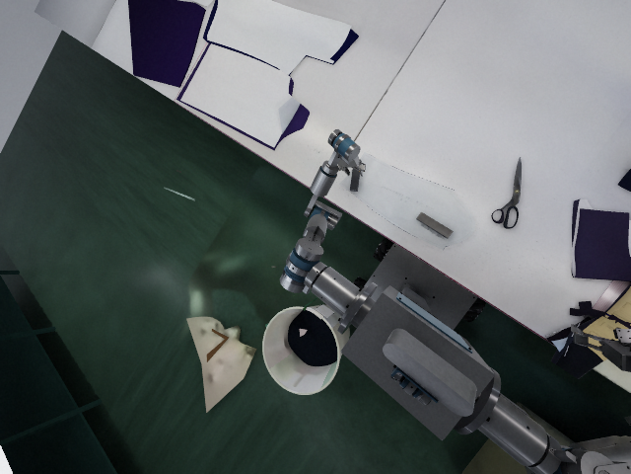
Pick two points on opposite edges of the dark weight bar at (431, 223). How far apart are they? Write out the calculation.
Real size ≈ 15.2 cm
Opposite edges: (418, 215), (450, 235)
Apparent size = √((450 − 418)² + (235 − 215)²) = 38 px
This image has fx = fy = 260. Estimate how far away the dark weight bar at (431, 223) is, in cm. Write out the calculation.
Distance = focal length × real size / apparent size = 260 × 15.2 / 38 = 104.0 cm
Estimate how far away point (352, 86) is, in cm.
132.9
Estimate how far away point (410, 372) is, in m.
0.44
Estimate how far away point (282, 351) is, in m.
1.81
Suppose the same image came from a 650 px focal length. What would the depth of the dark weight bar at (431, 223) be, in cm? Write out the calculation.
Distance = focal length × real size / apparent size = 650 × 15.2 / 38 = 260.0 cm
